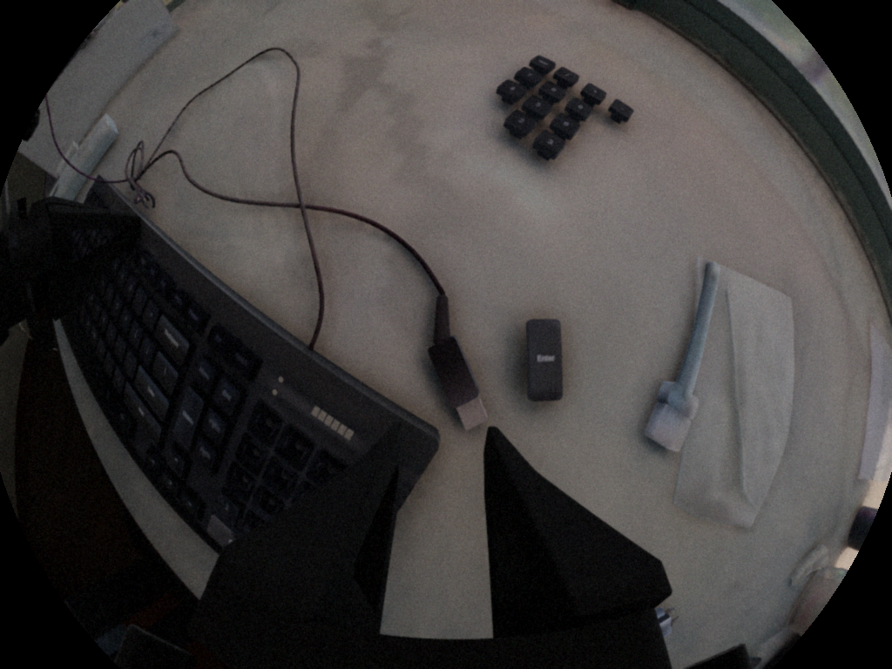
- length estimate for the enter keycap at pixel x=546, y=346 (millimetres): 37
